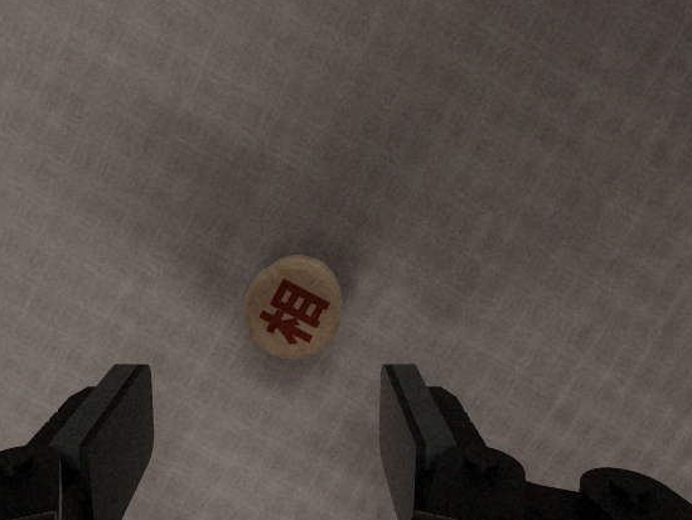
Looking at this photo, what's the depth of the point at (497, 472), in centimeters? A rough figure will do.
9 cm.
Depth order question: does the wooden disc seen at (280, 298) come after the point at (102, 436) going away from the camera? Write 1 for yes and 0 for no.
1
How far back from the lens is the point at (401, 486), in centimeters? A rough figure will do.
11 cm.
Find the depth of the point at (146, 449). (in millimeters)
127 mm.
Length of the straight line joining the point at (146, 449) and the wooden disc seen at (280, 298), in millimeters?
45 mm.
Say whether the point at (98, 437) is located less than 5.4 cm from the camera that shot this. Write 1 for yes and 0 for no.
0
